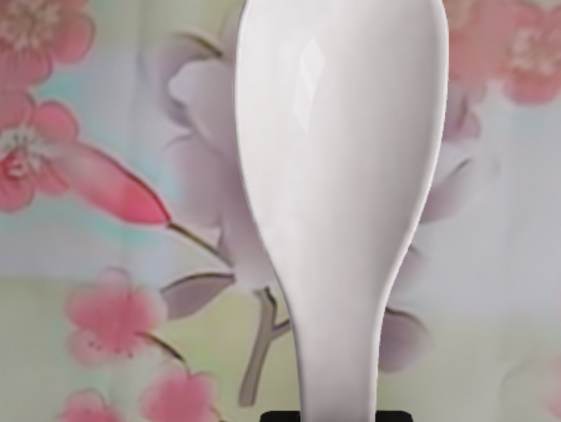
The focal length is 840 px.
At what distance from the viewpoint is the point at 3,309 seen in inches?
8.63

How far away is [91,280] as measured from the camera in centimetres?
21.9

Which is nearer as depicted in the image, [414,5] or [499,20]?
[414,5]

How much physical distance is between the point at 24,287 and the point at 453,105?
12.1 centimetres

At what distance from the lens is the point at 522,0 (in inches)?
8.77

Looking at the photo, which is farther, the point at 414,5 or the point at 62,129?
the point at 62,129

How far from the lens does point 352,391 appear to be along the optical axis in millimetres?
151

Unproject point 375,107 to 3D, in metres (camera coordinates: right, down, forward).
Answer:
(0.018, -0.019, 0.156)

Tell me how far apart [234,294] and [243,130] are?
3.14 inches

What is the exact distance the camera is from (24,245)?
0.22 metres

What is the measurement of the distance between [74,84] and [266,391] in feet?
0.31

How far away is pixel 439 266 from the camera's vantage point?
0.713ft

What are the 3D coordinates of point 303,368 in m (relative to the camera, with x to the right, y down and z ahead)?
(0.004, 0.028, 0.150)

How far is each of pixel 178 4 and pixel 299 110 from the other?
8.5 centimetres

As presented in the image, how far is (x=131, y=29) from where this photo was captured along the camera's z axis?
0.737 feet

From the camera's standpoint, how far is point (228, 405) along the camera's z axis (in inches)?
8.48
